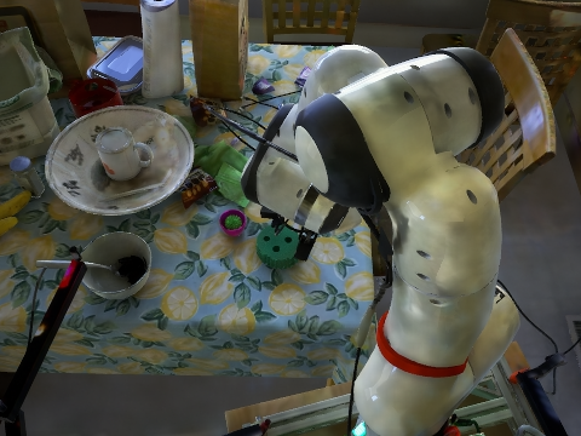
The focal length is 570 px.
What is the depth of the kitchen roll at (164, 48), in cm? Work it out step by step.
Real span ≈ 9.4 cm
Edge pixels: (142, 49), (181, 48)
Apparent span = sqrt((181 - 142)^2 + (49 - 48)^2) = 39 px
Depth = focal length * real span / apparent span = 570 * 9.4 / 39 = 137.4 cm
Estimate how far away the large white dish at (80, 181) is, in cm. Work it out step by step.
Real span ≈ 33.2 cm
Edge pixels: (45, 160), (193, 160)
Apparent span = 193 - 45 = 148 px
Depth = focal length * real span / apparent span = 570 * 33.2 / 148 = 127.9 cm
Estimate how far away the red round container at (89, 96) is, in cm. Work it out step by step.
Real span ≈ 12.0 cm
Edge pixels: (70, 102), (117, 88)
Apparent span = sqrt((117 - 70)^2 + (102 - 88)^2) = 49 px
Depth = focal length * real span / apparent span = 570 * 12.0 / 49 = 139.6 cm
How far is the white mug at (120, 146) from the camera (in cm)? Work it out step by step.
Real span ≈ 12.2 cm
Edge pixels: (111, 127), (135, 175)
Apparent span = sqrt((135 - 111)^2 + (175 - 127)^2) = 54 px
Depth = focal length * real span / apparent span = 570 * 12.2 / 54 = 128.8 cm
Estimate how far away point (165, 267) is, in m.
1.234
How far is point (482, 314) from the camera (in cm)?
60.1
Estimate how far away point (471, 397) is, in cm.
109.8
